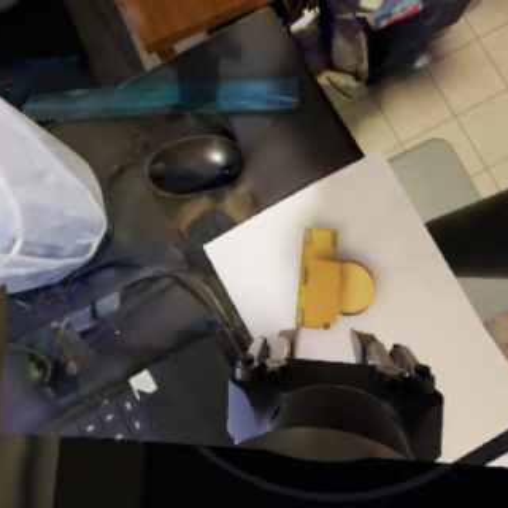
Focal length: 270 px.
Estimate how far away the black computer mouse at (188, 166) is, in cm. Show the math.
Actual size ≈ 9.9 cm
Opposite edges: (147, 173), (244, 157)
Size in the image = sqrt((244 - 147)^2 + (173 - 157)^2) = 98 px
Depth = focal length * actual size / size in the image = 270 * 9.9 / 98 = 27.3 cm
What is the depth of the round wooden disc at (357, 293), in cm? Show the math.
Actual size ≈ 5.2 cm
Opposite edges: (357, 262), (357, 313)
Size in the image = 313 - 262 = 51 px
Depth = focal length * actual size / size in the image = 270 * 5.2 / 51 = 27.5 cm
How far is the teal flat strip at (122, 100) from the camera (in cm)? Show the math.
Actual size ≈ 31.0 cm
Opposite edges: (22, 106), (298, 91)
Size in the image = sqrt((298 - 22)^2 + (106 - 91)^2) = 276 px
Depth = focal length * actual size / size in the image = 270 * 31.0 / 276 = 30.3 cm
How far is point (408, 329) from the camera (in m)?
0.268
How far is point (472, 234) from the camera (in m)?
0.377
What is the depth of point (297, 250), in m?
0.277
